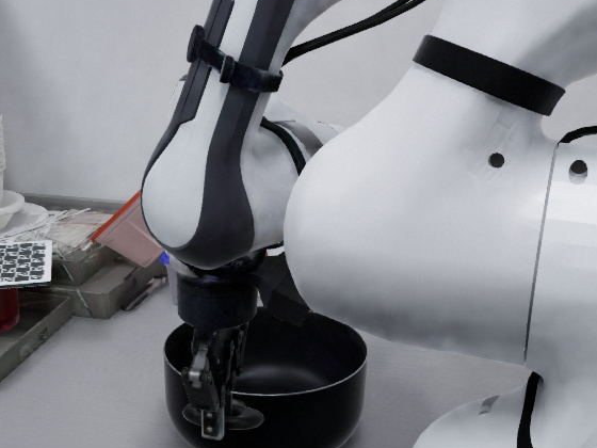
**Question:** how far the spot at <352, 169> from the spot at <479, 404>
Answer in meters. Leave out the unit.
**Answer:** 0.156

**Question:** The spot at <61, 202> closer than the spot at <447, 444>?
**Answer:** nope

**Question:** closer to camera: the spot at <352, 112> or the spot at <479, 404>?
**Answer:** spot at <479, 404>

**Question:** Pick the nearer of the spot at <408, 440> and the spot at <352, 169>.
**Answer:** spot at <352, 169>

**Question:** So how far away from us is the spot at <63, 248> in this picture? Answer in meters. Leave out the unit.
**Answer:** 1.357

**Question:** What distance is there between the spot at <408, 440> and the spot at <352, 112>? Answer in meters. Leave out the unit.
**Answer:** 0.650

